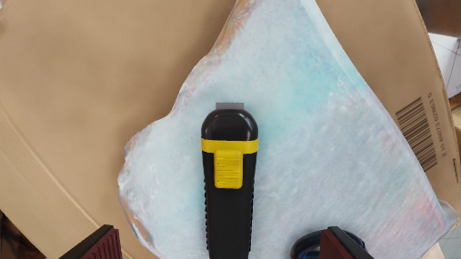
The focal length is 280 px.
> What is the projected distance from the fingertips to the point at column 196, row 2 along the approach direction? No need to be exact. Spell it out.
Four inches
> Looking at this wrist-camera photo, should the end effector go up or down to be pointed right at the point at column 196, row 2?
Up
